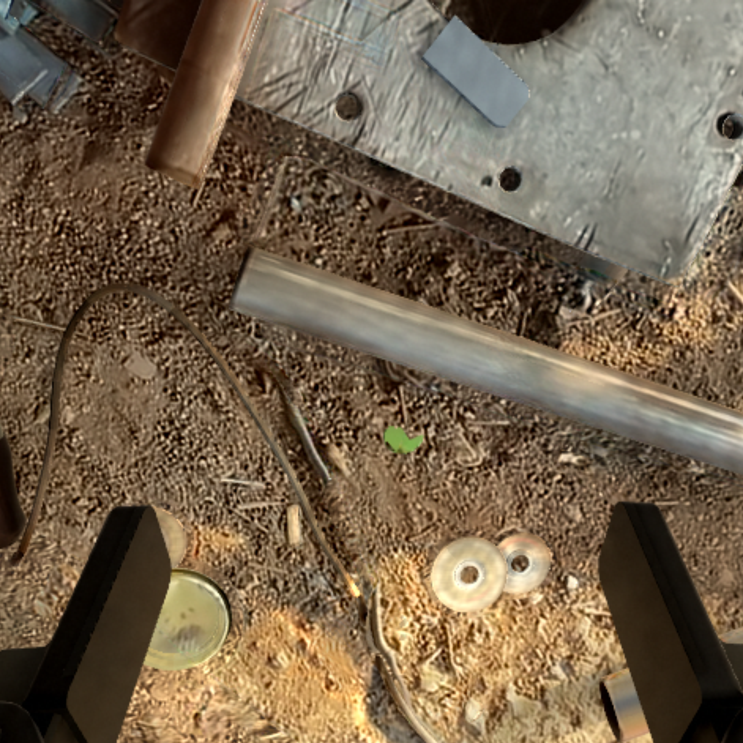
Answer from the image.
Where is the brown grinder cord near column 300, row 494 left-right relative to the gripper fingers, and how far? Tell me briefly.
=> Should be 63 millimetres left.
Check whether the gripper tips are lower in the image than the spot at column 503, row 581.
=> No.
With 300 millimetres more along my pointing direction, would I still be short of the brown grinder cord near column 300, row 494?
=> no
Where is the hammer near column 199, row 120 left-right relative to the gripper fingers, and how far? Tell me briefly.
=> 103 millimetres left.
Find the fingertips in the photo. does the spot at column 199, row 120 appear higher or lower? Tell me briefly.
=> The spot at column 199, row 120 is higher in the photo.
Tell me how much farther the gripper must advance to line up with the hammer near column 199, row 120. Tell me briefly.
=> Roughly 266 millimetres ahead of the tips.
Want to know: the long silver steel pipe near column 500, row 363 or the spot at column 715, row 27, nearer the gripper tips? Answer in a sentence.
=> The long silver steel pipe near column 500, row 363 — that one's closer.
